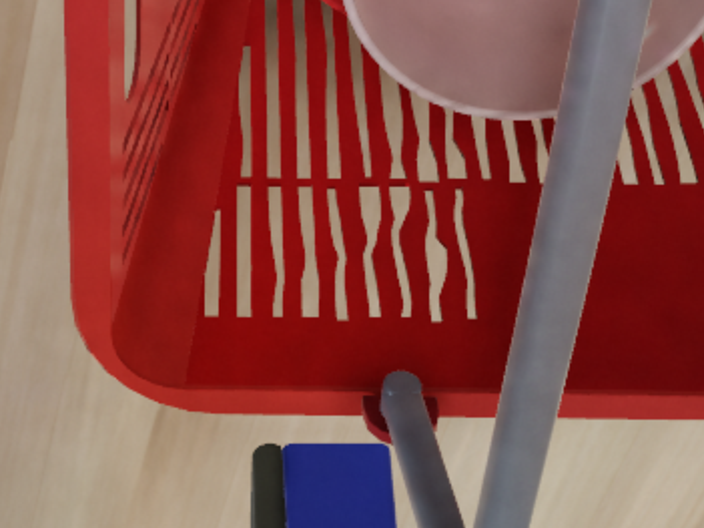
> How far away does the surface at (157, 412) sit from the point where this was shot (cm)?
53.4
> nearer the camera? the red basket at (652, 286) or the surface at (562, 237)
surface at (562, 237)
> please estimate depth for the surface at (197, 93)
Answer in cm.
39.0
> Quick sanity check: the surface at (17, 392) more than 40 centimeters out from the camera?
Yes
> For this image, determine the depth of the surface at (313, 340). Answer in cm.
35.1
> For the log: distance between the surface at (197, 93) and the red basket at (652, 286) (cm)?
11.9
